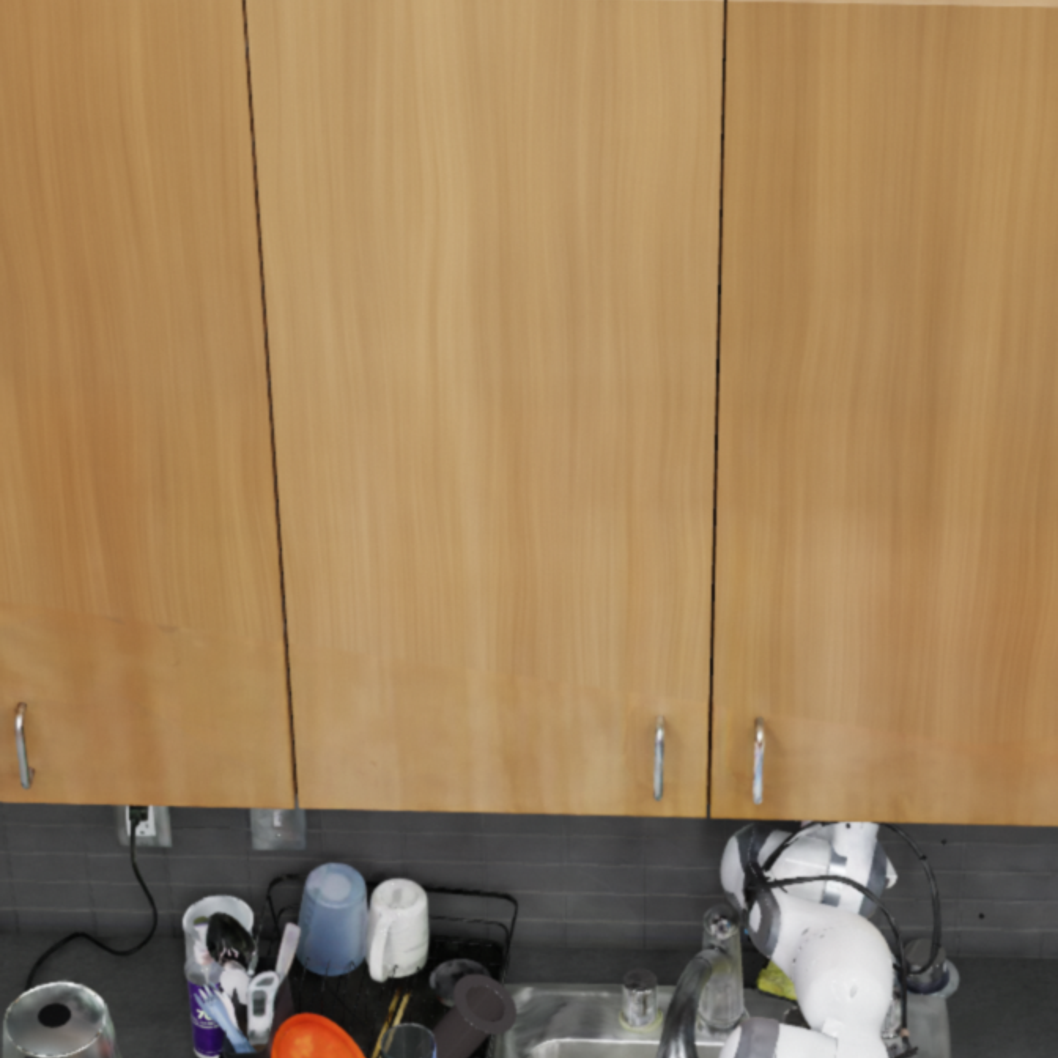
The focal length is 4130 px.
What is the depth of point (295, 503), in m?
4.297
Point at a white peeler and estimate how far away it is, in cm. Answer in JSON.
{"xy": [266, 981], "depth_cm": 480.2}
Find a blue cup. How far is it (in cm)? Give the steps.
Location: (329, 932)
Edges: (299, 916), (366, 922)
Apparent size = sqrt((366 - 299)**2 + (922 - 916)**2) = 67 px
Real size ~ 8.2 cm
Depth = focal length * real size / apparent size = 4130 * 8.2 / 67 = 505.5 cm
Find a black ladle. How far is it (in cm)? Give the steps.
Location: (238, 947)
Edges: (206, 935), (257, 950)
Apparent size = sqrt((257 - 206)**2 + (950 - 935)**2) = 53 px
Real size ~ 6.3 cm
Depth = focal length * real size / apparent size = 4130 * 6.3 / 53 = 490.9 cm
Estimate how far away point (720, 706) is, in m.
4.457
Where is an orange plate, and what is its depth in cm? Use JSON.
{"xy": [309, 1049], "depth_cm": 484.5}
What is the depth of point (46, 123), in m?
4.002
